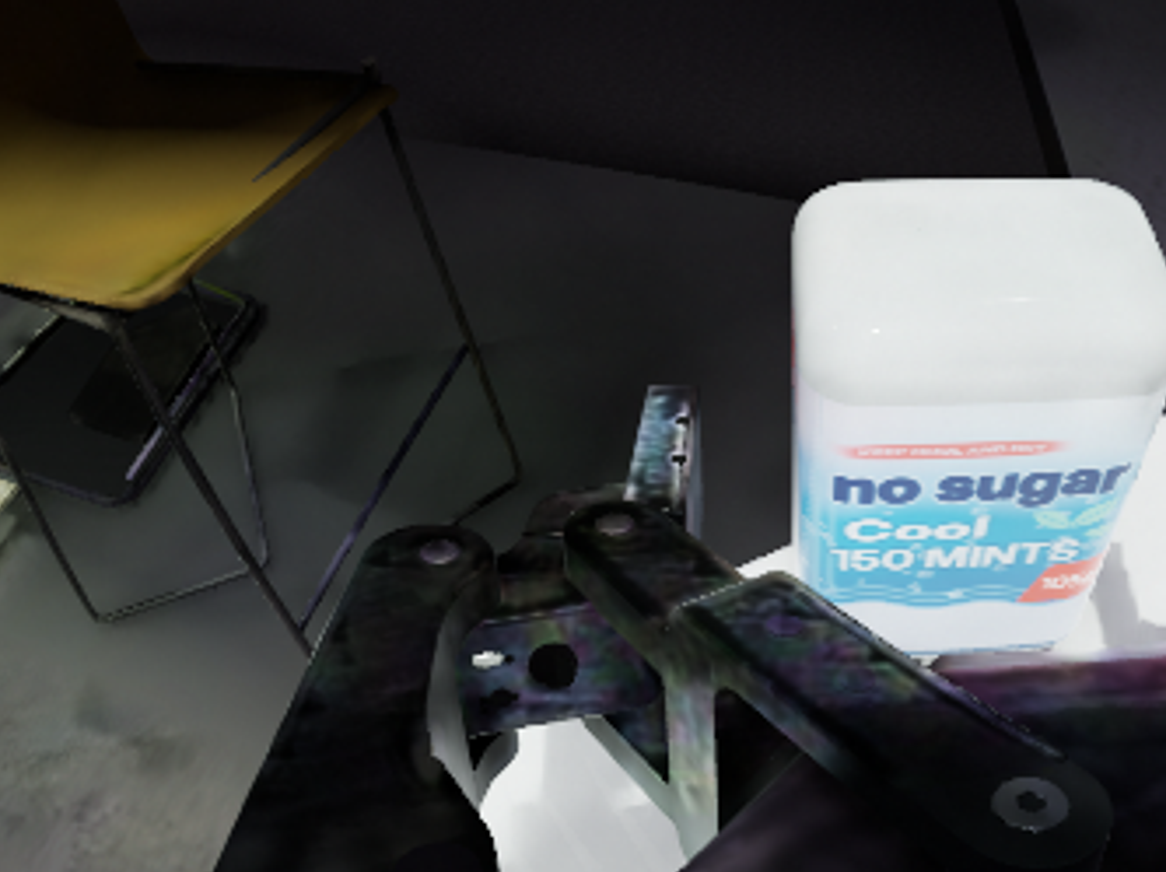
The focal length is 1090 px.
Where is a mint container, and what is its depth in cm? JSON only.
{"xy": [1048, 390], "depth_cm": 15.2}
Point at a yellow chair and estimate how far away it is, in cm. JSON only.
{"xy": [15, 180], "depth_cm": 96.1}
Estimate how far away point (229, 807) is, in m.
1.21
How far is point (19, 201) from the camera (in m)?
0.93
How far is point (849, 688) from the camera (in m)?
0.08
